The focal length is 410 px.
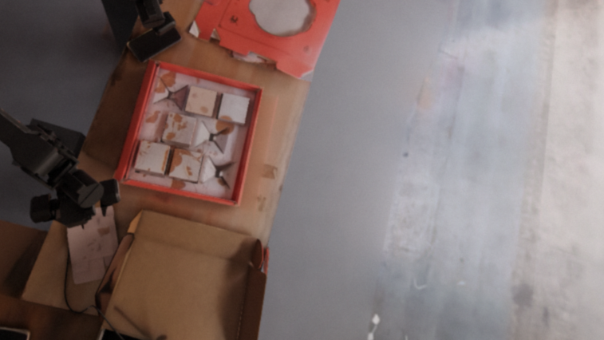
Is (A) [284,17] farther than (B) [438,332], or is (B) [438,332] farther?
(B) [438,332]

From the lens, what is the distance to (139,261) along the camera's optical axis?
45.02 inches

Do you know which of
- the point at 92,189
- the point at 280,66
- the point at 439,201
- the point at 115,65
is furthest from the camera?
the point at 439,201

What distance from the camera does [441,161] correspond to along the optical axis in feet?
7.674

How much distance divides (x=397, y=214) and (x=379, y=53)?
0.899m

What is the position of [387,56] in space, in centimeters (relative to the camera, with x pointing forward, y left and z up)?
(231.1, -49.0, 65.7)

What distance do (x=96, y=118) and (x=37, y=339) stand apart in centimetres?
60.8

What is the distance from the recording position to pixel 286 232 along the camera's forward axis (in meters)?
2.040

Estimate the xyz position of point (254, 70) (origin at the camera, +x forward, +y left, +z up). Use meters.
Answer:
(1.331, 0.161, 0.335)

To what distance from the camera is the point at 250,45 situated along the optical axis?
1.308m

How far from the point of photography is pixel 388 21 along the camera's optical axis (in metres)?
2.339

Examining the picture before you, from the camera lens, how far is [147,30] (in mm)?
1243

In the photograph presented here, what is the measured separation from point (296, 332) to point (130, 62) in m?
1.440

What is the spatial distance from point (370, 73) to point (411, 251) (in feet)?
3.223

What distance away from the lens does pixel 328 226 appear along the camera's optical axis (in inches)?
82.92

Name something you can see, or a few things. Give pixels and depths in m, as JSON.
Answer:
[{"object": "open brown cardboard box", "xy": [167, 302], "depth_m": 1.130}, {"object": "red gift tray", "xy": [224, 150], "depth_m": 1.234}]

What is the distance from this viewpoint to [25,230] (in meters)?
1.097

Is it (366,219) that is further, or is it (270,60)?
(366,219)
